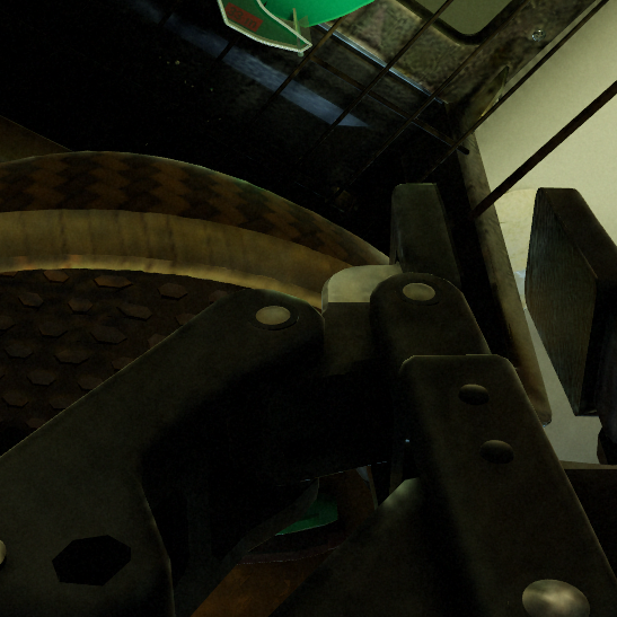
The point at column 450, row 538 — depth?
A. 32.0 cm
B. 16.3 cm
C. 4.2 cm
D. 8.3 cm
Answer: D
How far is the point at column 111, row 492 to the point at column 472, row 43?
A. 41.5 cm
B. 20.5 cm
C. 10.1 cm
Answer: A
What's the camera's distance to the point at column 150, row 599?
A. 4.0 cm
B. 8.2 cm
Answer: B
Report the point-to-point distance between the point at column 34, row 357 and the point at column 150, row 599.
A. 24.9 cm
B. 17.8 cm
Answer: A
